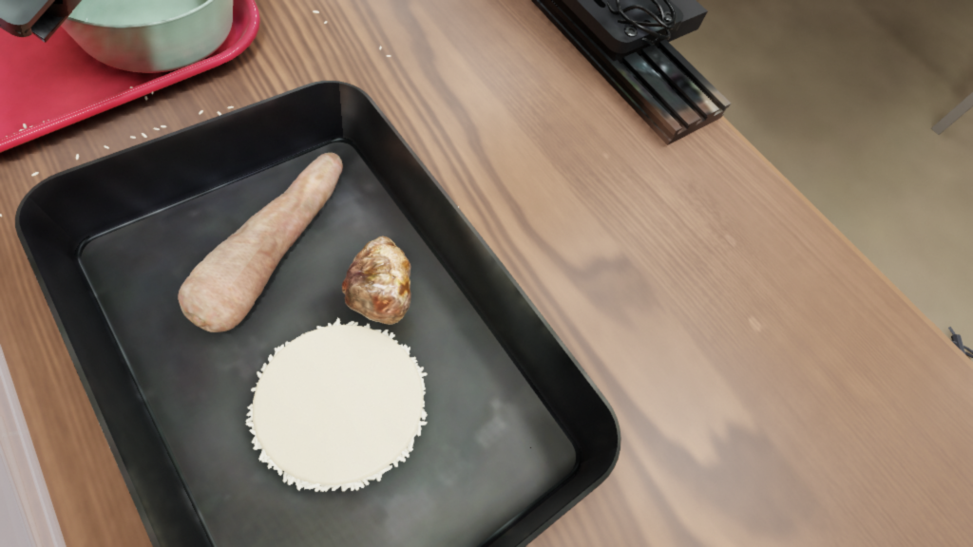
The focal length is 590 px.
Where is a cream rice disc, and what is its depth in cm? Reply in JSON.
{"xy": [338, 395], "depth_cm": 29.8}
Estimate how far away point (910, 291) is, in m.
1.386
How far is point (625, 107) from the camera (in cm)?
44.5
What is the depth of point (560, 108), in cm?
43.5
